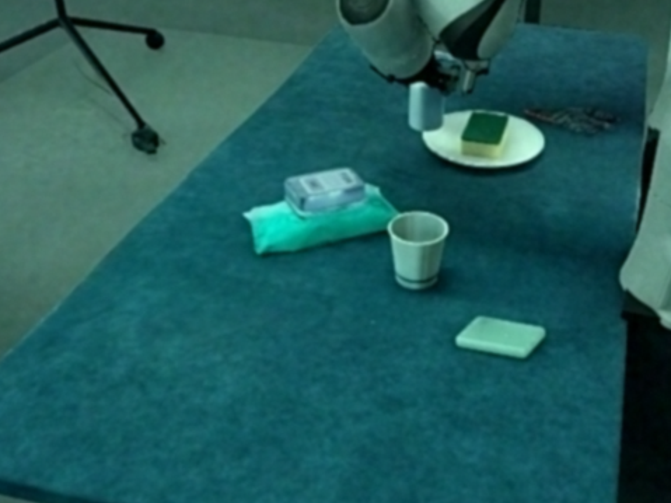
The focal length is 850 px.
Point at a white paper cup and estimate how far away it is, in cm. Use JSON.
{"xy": [412, 251], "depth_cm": 105.1}
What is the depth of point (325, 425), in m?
0.884
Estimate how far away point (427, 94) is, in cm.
130.4
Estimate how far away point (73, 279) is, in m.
2.255
